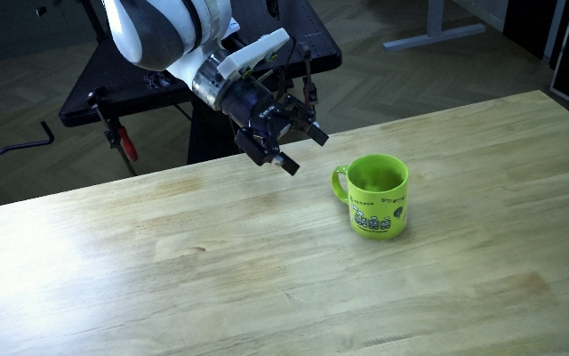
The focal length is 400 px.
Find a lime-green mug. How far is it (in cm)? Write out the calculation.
Position in the image: (371, 175)
Endpoints: (369, 154), (369, 239)
Size in the image = 239 − 154 = 85 px
Real size ≈ 12.4 cm
Distance = focal length × real size ÷ size in the image = 400 × 12.4 ÷ 85 = 58.4 cm
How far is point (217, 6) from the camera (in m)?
0.563
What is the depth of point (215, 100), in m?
0.624
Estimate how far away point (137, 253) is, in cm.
65.1
